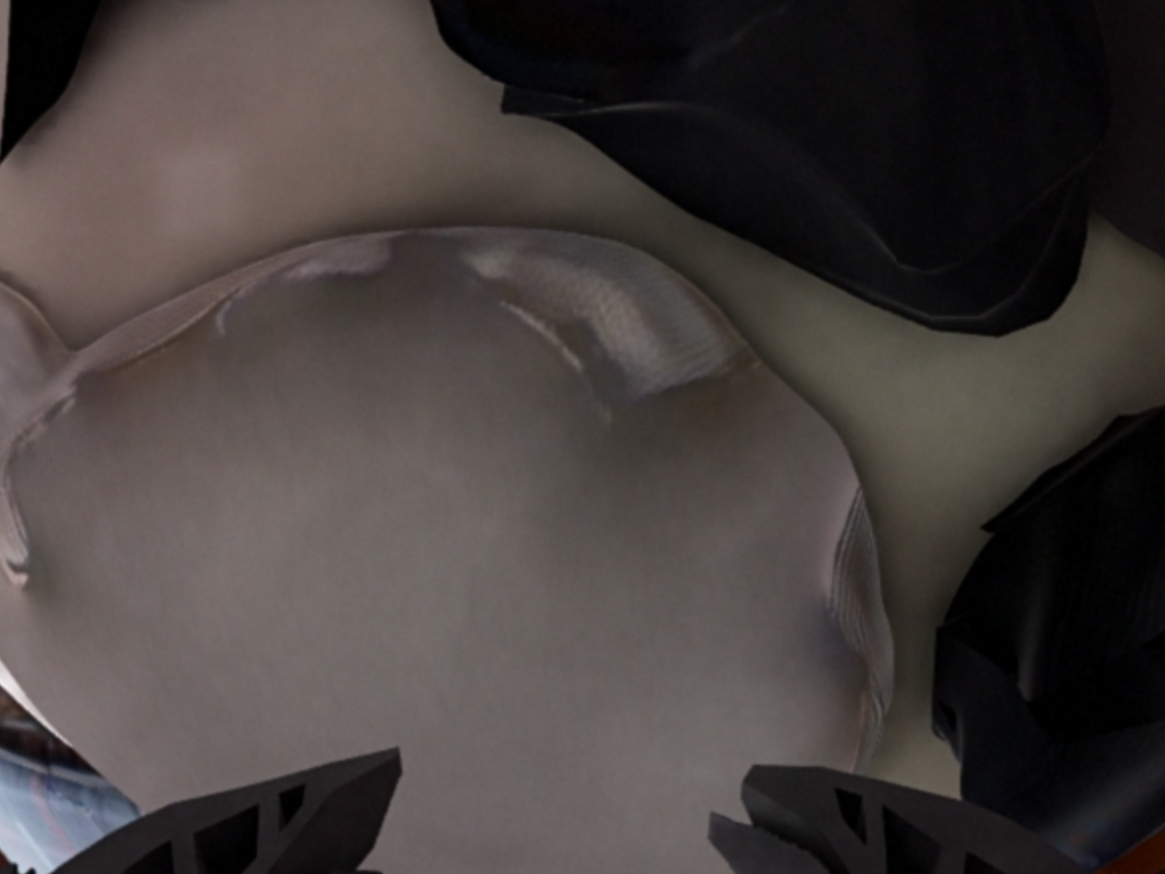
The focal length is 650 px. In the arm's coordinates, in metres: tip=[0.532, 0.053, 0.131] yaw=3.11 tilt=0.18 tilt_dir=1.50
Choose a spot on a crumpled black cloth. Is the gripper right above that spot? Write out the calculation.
Crumpled black cloth: pixel (50, 8)
Going straight down, the gripper lands at: (569, 584)
Gap right in the image: about -0.145 m
Gap up in the image: about 0.158 m
Image right, in the arm's axes = (cos(yaw), sin(yaw)) = (cos(3.11), sin(3.11)) = (-1.000, 0.032)
Image up, in the arm's axes = (-sin(yaw), cos(yaw)) = (-0.032, -1.000)
Move = gap right * image right + gap up * image up = -0.145 * (-1.000, 0.032) + 0.158 * (-0.032, -1.000) = (0.140, -0.163) m
New position = tip + move = (0.532, 0.053) + (0.140, -0.163) = (0.672, -0.110) m
Length of the move = sqrt(0.140^2 + (-0.163)^2) = 0.215 m
Lined up (within 0.02 m)? 0.215 >= 0.02, so no
